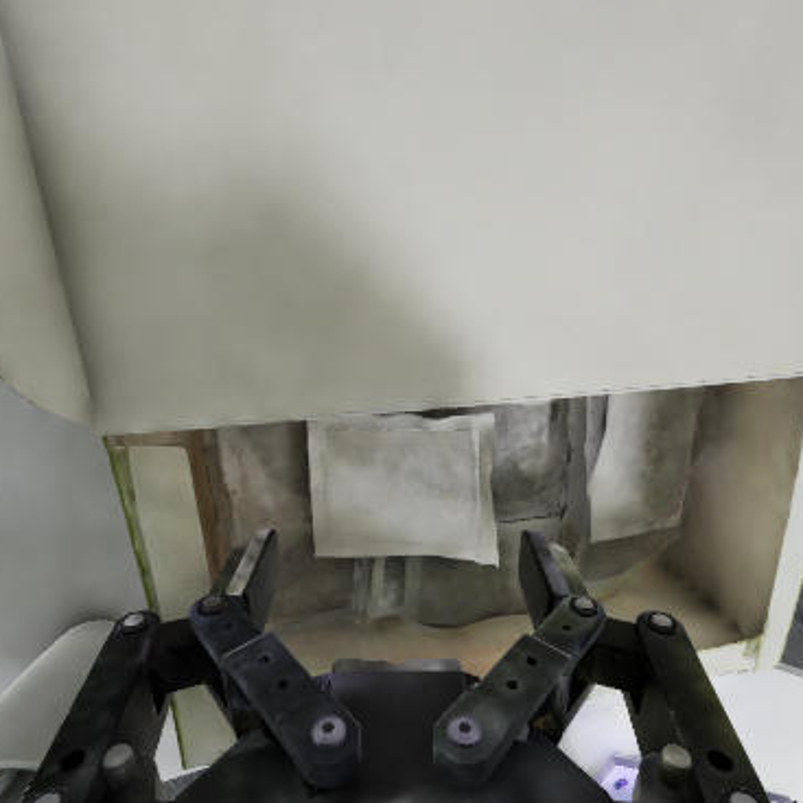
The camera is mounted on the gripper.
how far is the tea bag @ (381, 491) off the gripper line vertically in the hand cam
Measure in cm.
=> up: 0.5 cm
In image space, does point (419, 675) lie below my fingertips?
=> yes
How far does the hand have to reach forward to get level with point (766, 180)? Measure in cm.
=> 1.2 cm
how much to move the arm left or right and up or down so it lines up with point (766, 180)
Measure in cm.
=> right: 11.3 cm, then up: 11.9 cm
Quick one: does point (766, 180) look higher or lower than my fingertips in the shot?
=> higher
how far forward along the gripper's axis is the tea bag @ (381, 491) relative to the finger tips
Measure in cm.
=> 2.2 cm
